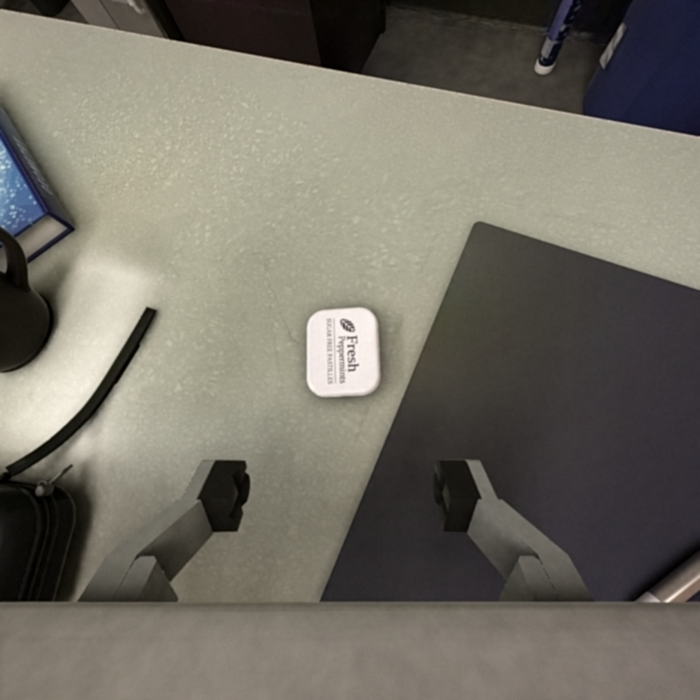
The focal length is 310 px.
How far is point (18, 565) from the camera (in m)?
0.174
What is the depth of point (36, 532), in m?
0.182
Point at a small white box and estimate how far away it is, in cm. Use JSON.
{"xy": [345, 352], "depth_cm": 20.9}
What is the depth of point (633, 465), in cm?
18.7
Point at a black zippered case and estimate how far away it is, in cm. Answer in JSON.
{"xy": [42, 525], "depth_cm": 18.6}
